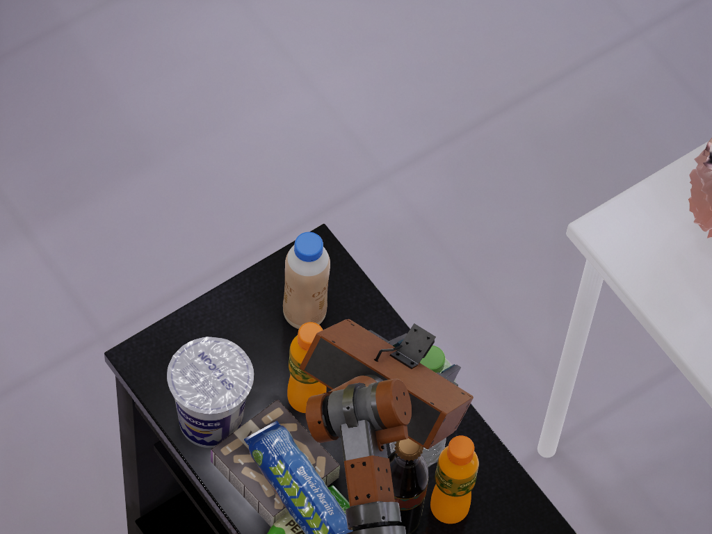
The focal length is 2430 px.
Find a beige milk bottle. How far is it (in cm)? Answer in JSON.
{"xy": [310, 285], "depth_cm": 278.3}
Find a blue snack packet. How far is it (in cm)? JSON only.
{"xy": [315, 502], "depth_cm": 269.4}
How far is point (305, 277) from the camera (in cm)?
277.0
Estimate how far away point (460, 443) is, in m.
2.64
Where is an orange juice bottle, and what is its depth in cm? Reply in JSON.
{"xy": [446, 490], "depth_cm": 268.7}
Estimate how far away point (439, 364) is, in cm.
260.4
